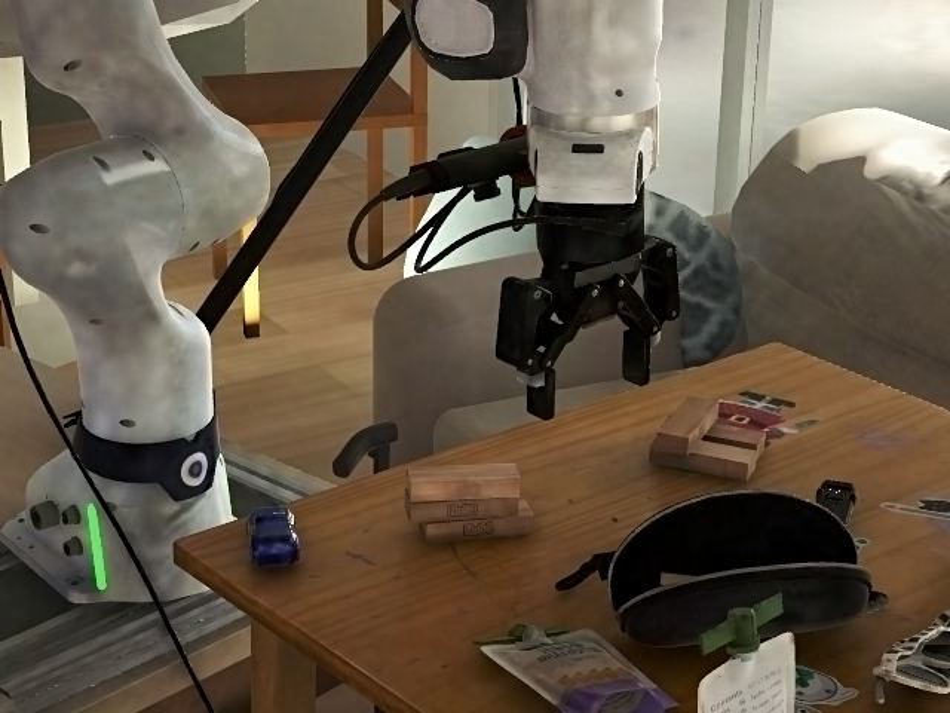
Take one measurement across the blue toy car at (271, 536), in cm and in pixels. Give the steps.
Actual size ≈ 3.1 cm
Endpoints: (249, 539), (295, 534)
Size in the image = √((295 − 249)² + (539 − 534)²) = 46 px
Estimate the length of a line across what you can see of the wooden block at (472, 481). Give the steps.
Actual size ≈ 7.7 cm
Endpoints: (406, 484), (519, 479)
Size in the image = √((519 − 406)² + (484 − 479)²) = 113 px
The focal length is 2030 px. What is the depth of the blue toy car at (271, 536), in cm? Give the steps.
Depth = focal length × actual size ÷ size in the image = 2030 × 3.1 ÷ 46 = 136.8 cm
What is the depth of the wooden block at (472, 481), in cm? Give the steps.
Depth = focal length × actual size ÷ size in the image = 2030 × 7.7 ÷ 113 = 138.3 cm
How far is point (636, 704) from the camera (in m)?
1.19
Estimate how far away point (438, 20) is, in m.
1.34
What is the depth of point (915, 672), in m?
1.23
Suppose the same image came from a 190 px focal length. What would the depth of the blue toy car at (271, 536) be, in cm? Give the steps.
Depth = focal length × actual size ÷ size in the image = 190 × 3.1 ÷ 46 = 12.8 cm
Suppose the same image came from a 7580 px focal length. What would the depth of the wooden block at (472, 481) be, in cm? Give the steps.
Depth = focal length × actual size ÷ size in the image = 7580 × 7.7 ÷ 113 = 516.5 cm
